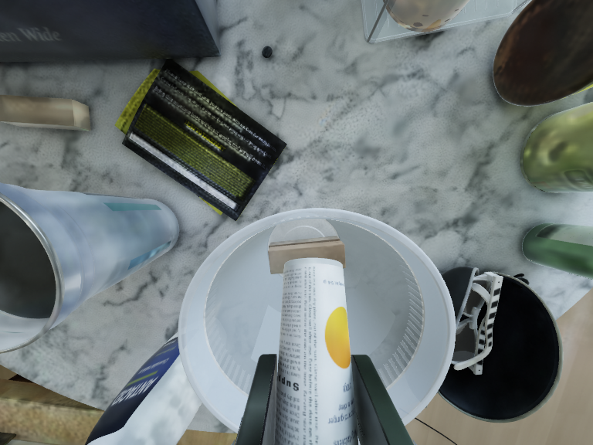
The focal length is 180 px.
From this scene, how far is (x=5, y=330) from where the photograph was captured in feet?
0.358

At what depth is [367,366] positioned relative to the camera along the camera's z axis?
0.208 ft

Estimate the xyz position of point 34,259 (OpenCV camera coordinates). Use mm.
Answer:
(-203, 28, 142)

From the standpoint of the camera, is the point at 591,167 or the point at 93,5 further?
the point at 591,167

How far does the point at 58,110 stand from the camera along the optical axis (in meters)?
0.178

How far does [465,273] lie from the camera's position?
183mm

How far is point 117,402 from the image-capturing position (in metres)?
0.140

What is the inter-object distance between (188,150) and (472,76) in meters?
0.300

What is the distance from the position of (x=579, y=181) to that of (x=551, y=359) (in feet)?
0.547

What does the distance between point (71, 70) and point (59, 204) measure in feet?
0.618

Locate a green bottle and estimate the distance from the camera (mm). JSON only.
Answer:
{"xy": [561, 246], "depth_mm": 177}

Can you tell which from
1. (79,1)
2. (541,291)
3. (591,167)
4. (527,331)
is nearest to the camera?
(79,1)

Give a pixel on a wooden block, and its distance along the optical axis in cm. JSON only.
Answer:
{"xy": [52, 107], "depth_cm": 17.7}

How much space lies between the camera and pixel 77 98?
190 millimetres

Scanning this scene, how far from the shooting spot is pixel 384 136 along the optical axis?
0.635 ft

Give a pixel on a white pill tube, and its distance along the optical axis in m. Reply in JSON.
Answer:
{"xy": [323, 393], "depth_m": 0.057}

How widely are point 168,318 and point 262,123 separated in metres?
0.258

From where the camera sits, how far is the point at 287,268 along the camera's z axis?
80 mm

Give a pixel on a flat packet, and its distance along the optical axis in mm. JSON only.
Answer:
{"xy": [171, 135], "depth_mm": 190}

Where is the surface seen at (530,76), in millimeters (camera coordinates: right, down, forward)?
(200, -125, 156)

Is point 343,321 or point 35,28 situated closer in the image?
point 343,321
